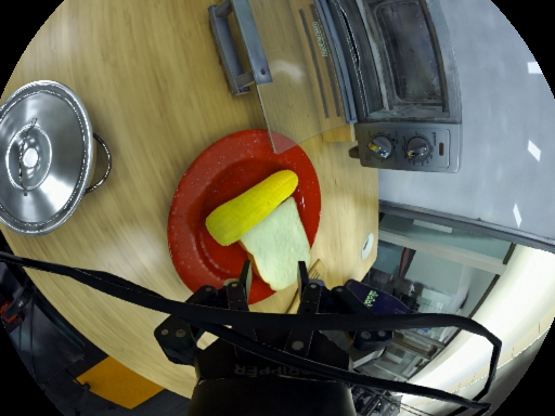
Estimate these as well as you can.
[request] How far is the gray toaster oven at (x=364, y=41) from me, looking through this camera? No need to be exact. Don't use digits.
[reply] twenty-nine centimetres
[request] Distance of the yellow corn at (x=221, y=226) from the lens? No need to be exact. Don't use digits.
[reply] twenty-two centimetres
[request] Please determine whether pixel (x=377, y=337) is closer to the camera than pixel (x=77, y=250). Reply YES or NO.
[reply] YES
